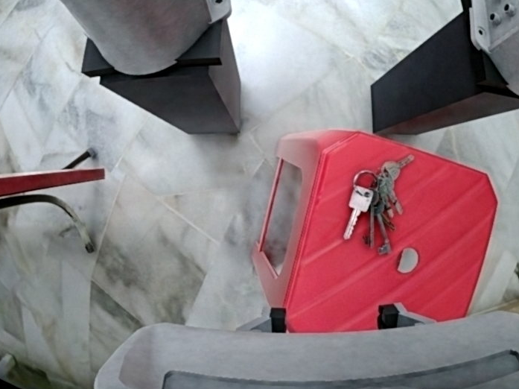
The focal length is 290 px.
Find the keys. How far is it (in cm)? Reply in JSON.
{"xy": [360, 200], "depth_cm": 31.6}
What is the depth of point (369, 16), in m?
0.793
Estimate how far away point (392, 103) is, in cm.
65.2
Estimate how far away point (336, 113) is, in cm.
78.0
